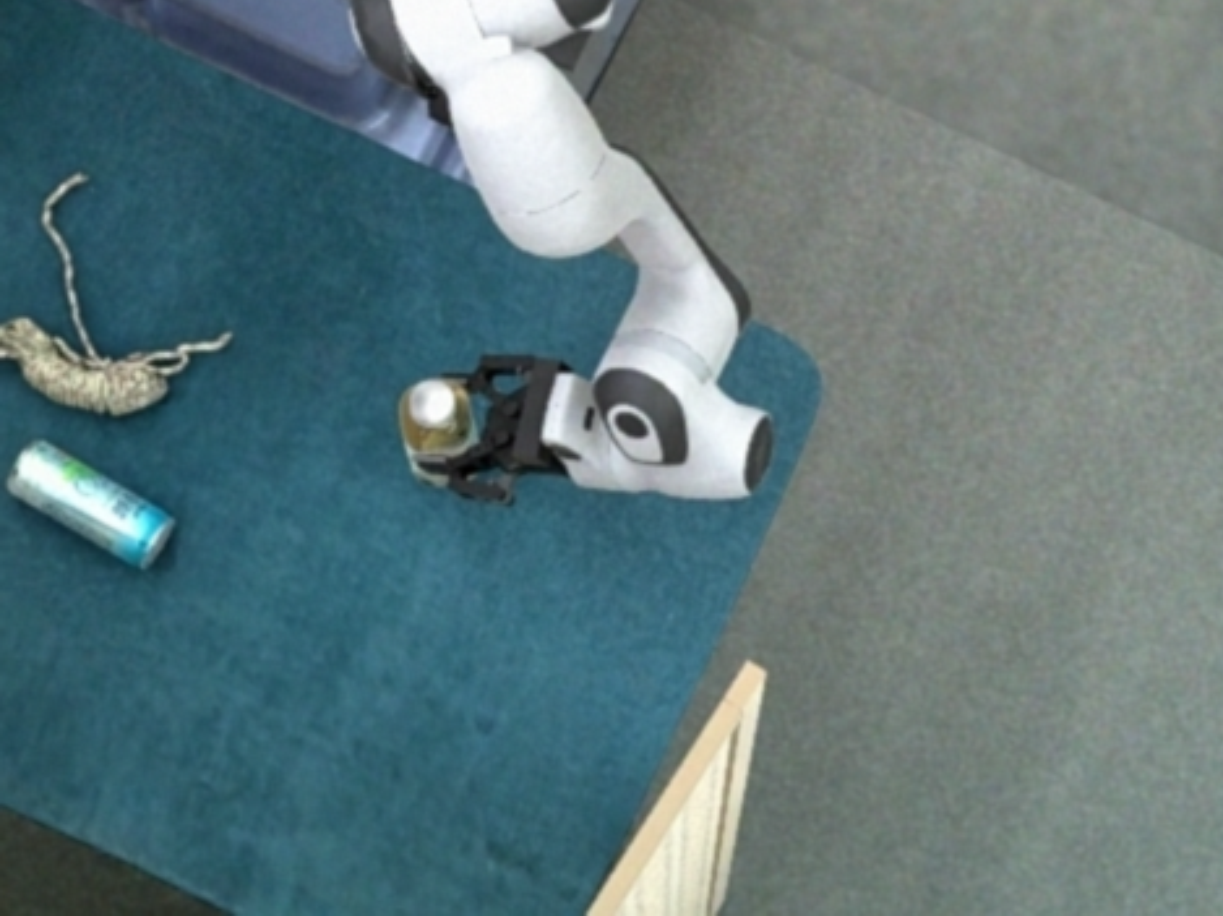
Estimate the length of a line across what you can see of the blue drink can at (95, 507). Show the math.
Actual size ≈ 15.4 cm
Edge pixels: (18, 461), (161, 546)
Apparent size = √((161 − 18)² + (546 − 461)²) = 166 px
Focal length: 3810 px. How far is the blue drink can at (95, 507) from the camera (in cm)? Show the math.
Depth = focal length × actual size / apparent size = 3810 × 15.4 / 166 = 353.5 cm
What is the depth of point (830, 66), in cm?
453.0
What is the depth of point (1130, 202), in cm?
452.4
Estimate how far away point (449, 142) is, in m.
4.035
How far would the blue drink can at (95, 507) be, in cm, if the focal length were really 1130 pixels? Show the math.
Depth = focal length × actual size / apparent size = 1130 × 15.4 / 166 = 104.8 cm
